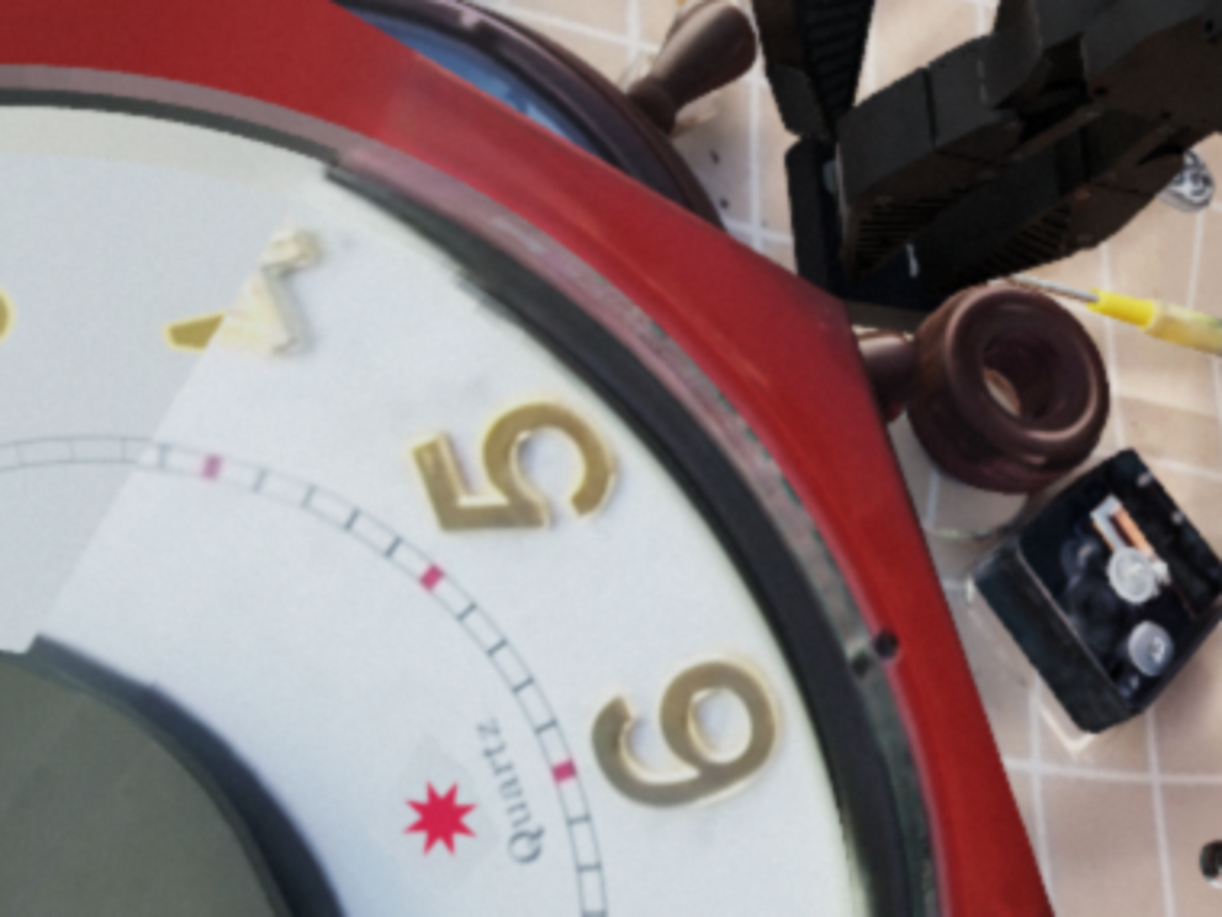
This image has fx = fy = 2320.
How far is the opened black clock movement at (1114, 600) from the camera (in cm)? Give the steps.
True size ≈ 6.0 cm
Endpoints: (1042, 507), (1173, 675)
Size in pixels = √((1173 − 1042)² + (675 − 507)²) = 213 px
Depth = focal length × true size ÷ size in pixels = 2320 × 6.0 ÷ 213 = 65.4 cm
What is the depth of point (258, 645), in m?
0.483
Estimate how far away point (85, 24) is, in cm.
49.5
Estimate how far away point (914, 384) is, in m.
0.626
